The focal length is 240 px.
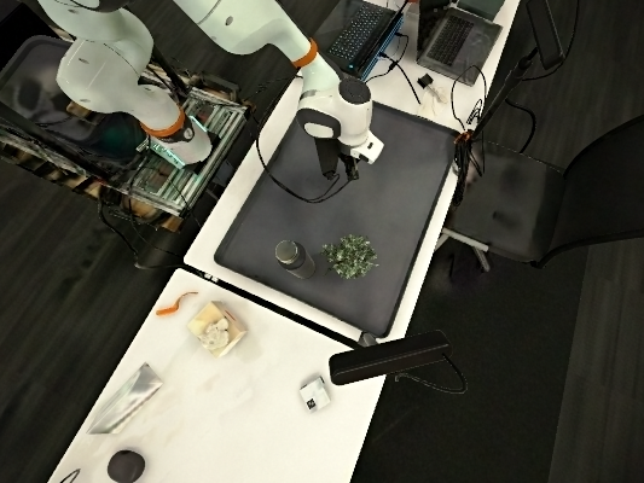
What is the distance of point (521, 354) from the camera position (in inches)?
49.47

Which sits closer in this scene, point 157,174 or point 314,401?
point 314,401

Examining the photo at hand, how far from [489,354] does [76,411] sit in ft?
7.54

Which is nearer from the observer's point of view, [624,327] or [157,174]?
[157,174]

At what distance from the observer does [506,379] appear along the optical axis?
1235 millimetres

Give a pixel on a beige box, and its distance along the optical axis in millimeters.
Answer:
(236, 331), 725 millimeters

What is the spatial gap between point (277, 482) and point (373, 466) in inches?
33.01

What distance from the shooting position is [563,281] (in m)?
1.32

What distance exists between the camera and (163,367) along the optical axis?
2.562 feet

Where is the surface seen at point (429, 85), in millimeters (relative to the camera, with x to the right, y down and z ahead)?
(445, -637, 928)

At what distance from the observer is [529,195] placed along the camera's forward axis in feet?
3.26

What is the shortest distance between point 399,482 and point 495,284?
1.19 meters

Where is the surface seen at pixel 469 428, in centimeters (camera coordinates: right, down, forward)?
(79.9, 99.7, 120.3)

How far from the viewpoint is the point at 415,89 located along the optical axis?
0.94 metres

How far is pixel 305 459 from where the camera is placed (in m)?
0.68

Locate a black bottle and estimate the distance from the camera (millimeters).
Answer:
(294, 268), 582 millimeters

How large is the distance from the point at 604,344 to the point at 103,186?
8.539 feet

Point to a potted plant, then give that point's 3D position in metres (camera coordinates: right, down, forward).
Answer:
(359, 261), at (0.116, 0.057, 0.687)

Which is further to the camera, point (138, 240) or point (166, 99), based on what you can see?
point (138, 240)

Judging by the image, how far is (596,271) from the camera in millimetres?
1320

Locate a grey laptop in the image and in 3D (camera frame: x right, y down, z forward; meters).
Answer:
(439, 38), at (0.516, -0.883, 0.984)
